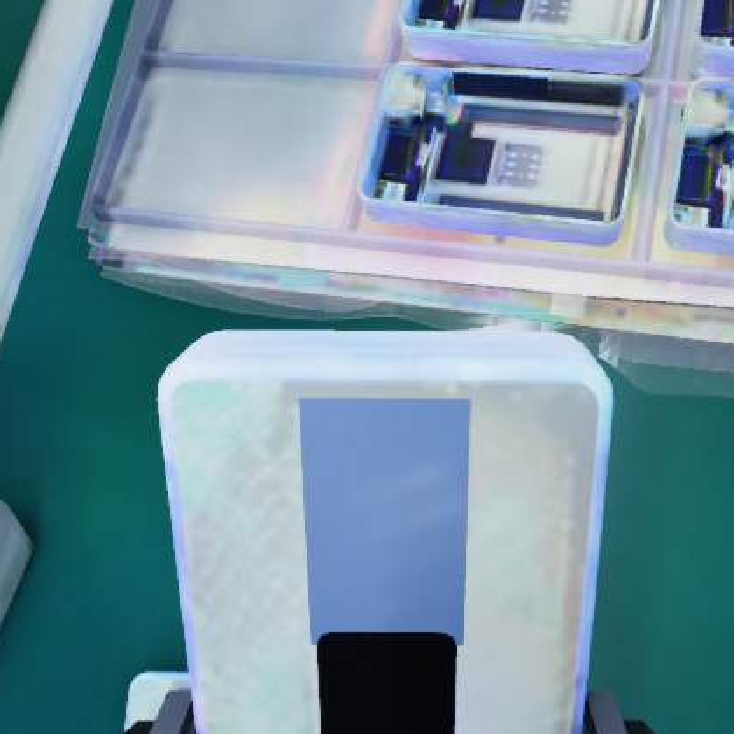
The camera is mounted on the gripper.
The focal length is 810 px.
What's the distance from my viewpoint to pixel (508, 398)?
11.6 cm

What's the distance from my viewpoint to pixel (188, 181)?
38.2 cm

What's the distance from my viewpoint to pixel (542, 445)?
11.7 cm

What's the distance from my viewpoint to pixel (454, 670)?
12.8 cm

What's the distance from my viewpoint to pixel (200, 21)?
41.5 cm

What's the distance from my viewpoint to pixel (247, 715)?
13.3 cm

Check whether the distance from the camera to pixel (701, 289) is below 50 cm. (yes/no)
yes

